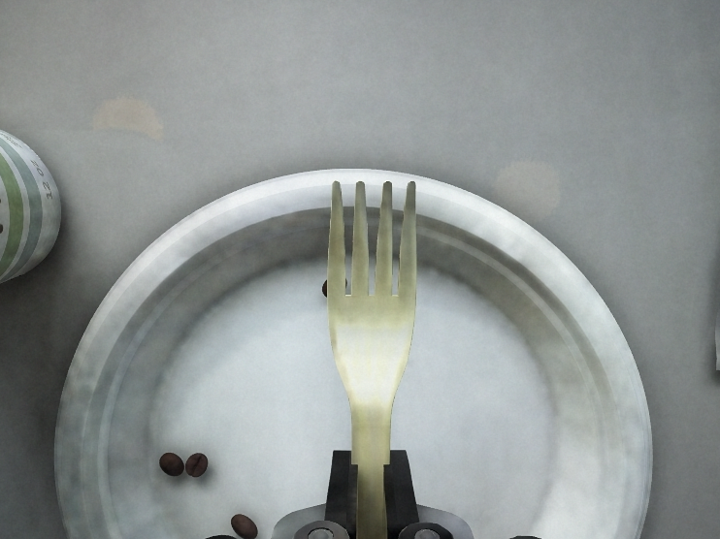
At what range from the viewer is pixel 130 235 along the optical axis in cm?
19.3

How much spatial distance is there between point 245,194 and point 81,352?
0.082 meters

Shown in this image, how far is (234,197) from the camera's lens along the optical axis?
0.573ft

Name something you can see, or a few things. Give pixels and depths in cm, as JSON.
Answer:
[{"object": "coffee bean", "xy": [245, 525], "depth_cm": 20.4}, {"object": "pale yellow fork", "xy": [356, 319], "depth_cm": 13.8}]

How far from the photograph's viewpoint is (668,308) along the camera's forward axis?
0.650 feet

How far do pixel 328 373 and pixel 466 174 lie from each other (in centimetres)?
9.4

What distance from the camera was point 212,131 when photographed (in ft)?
0.617

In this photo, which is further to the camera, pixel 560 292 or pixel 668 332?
pixel 668 332

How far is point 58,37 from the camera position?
7.21 inches

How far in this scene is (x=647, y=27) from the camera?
0.183 meters

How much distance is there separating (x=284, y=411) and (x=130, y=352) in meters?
0.062

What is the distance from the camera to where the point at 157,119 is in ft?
0.615

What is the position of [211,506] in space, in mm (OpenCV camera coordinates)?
(-61, 98, 208)

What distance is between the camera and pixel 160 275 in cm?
17.5

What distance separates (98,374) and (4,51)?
122 mm

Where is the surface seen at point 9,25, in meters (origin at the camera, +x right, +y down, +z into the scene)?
(-0.126, -0.088, 0.183)
